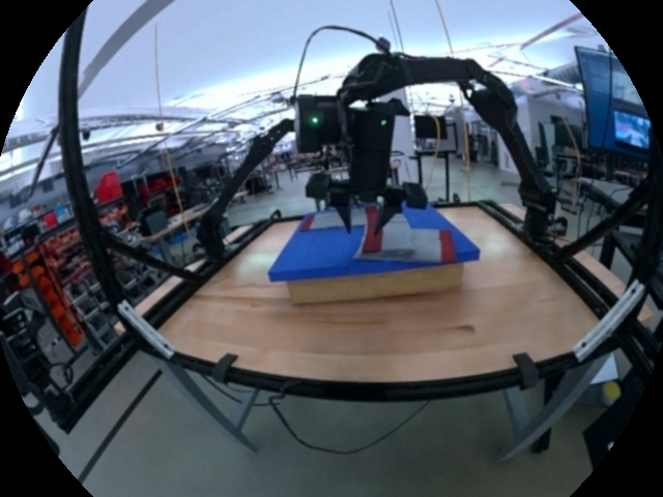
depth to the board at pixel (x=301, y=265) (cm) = 39
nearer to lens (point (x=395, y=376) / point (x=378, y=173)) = point (x=395, y=376)
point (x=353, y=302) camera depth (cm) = 41
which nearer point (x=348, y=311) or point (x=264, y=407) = point (x=348, y=311)
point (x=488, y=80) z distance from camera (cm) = 26
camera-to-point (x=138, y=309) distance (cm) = 48
